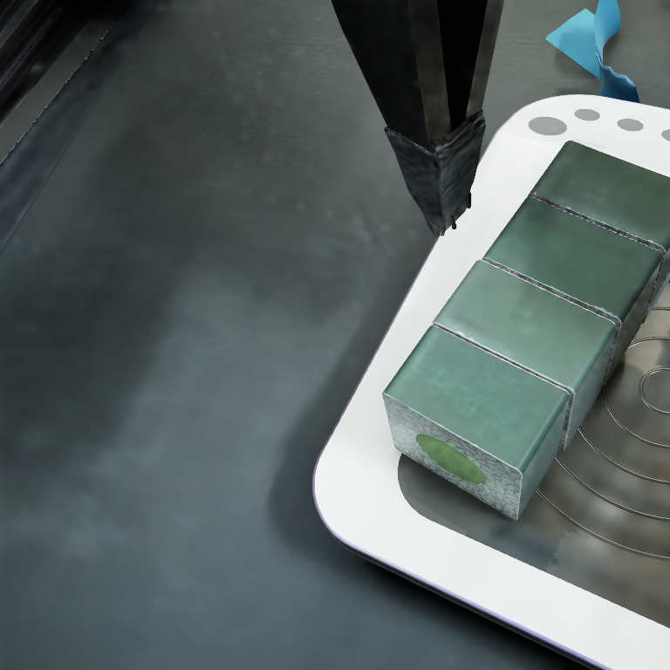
| the spot at [376, 74] depth (from camera) | 16 cm |
| the spot at [496, 545] depth (from camera) | 19 cm |
| the spot at [20, 317] depth (from camera) | 30 cm |
| the spot at [392, 664] depth (from camera) | 22 cm |
